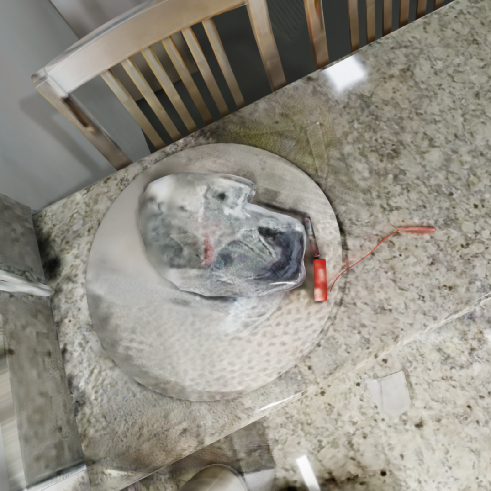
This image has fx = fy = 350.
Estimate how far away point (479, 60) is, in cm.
61.0
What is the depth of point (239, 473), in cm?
56.8
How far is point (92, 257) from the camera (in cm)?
59.5
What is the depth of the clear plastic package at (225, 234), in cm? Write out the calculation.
True span: about 26.9 cm
Edge pixels: (141, 233), (306, 236)
Span in the image = sqrt((306 - 141)^2 + (236 - 233)^2) = 165 px
Depth = focal length * true span / span in the image = 350 * 26.9 / 165 = 57.1 cm
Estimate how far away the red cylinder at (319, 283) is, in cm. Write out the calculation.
True span: about 6.3 cm
Edge pixels: (319, 259), (320, 301)
Span in the image = sqrt((320 - 319)^2 + (301 - 259)^2) = 42 px
Depth = focal length * true span / span in the image = 350 * 6.3 / 42 = 52.5 cm
